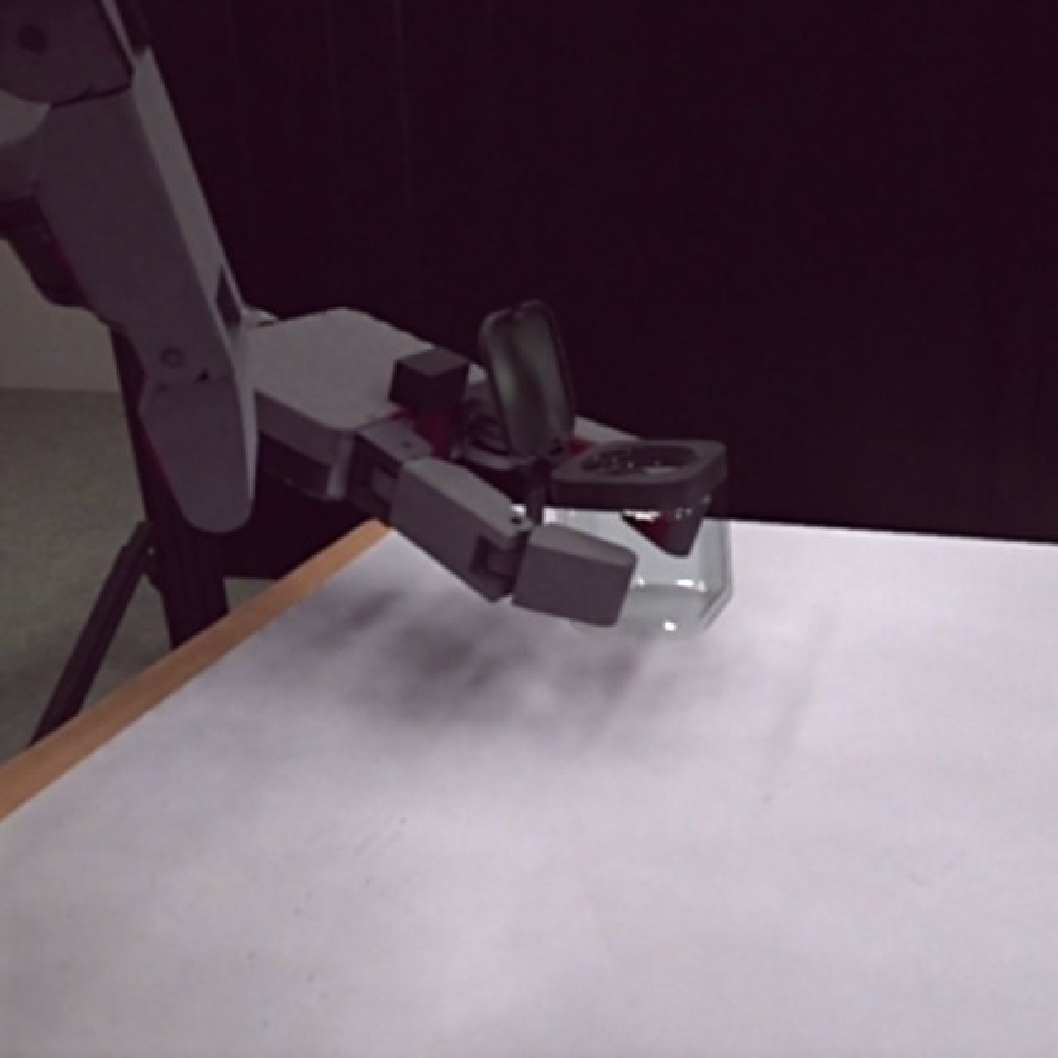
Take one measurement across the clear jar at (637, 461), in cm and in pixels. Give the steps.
Real size: about 9.5 cm
Endpoints: (525, 495), (706, 441)
Size in pixels = sqrt((706 - 525)^2 + (495 - 441)^2) = 189 px
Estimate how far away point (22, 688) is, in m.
2.021
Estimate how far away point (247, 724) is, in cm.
54.4
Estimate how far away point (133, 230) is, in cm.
25.4
